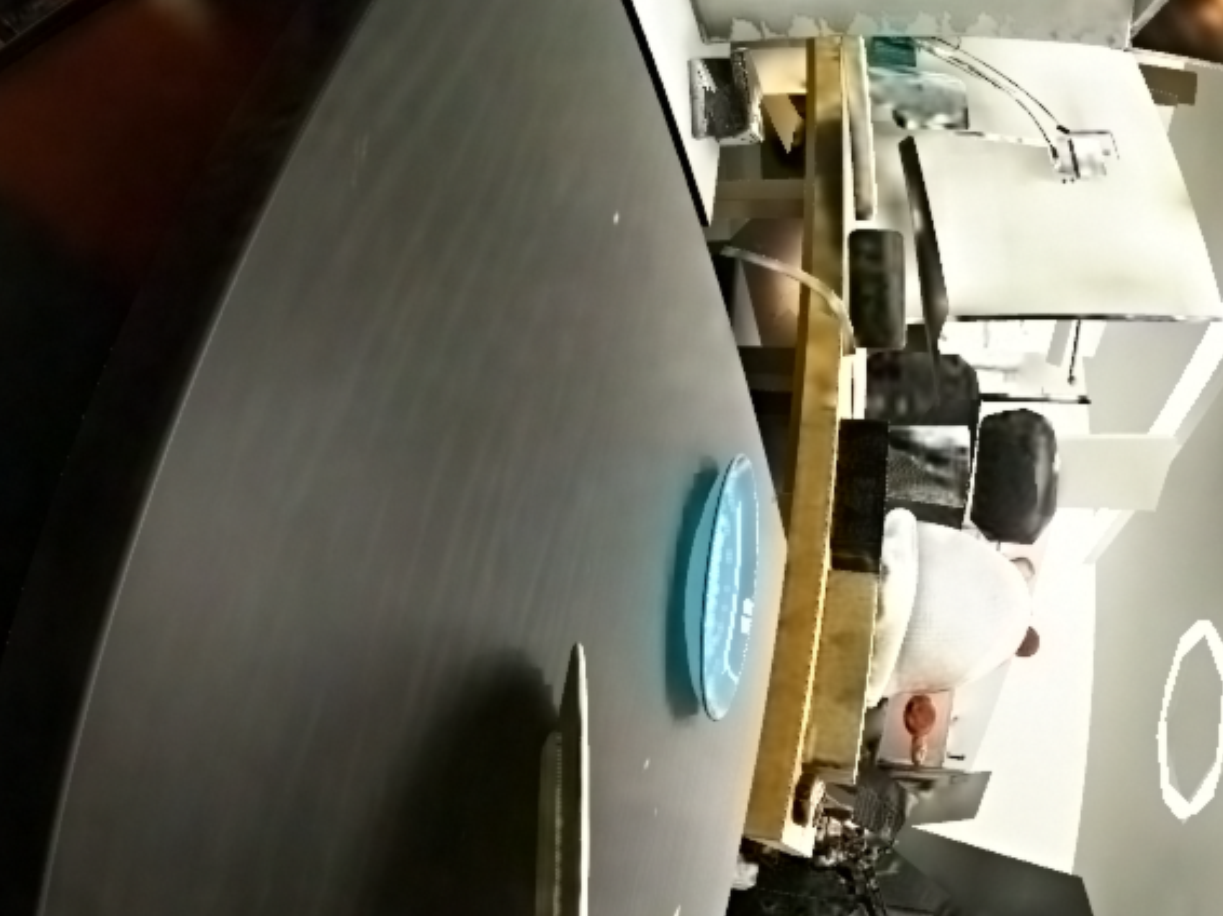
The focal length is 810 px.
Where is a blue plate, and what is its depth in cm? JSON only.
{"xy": [731, 549], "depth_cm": 31.8}
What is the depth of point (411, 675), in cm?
12.0
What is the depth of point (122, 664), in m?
0.071
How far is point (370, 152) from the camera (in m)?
0.099
